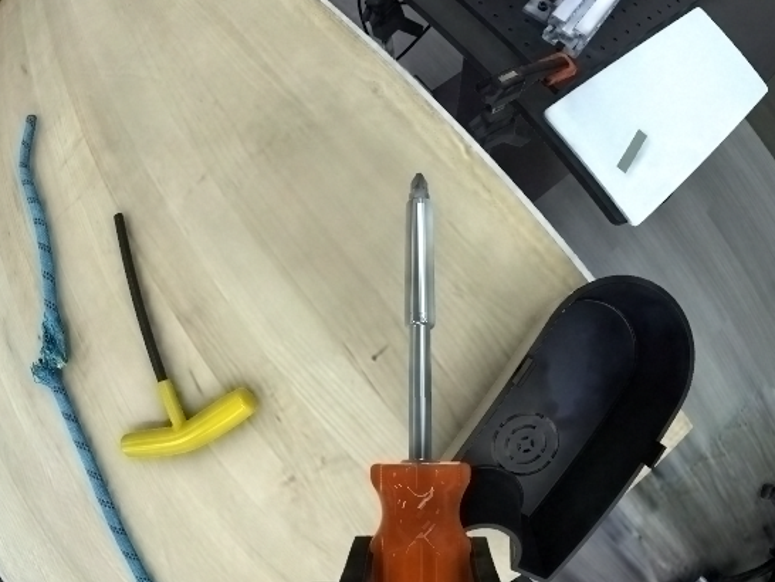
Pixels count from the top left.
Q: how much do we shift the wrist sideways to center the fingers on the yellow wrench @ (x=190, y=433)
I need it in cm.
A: Left by 15.6 cm.
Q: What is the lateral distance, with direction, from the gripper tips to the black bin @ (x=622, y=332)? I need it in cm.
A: Right by 13.1 cm.
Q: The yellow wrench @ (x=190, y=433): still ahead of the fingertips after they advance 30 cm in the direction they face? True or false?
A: False.
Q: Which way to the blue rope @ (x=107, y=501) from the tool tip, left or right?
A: Left.
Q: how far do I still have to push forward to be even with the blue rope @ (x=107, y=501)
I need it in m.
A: 0.148 m.
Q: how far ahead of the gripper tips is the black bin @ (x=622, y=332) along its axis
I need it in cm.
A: 12.9 cm.
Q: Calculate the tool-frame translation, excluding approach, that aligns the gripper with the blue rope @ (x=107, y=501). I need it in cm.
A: Left by 26.8 cm, then down by 8.3 cm.
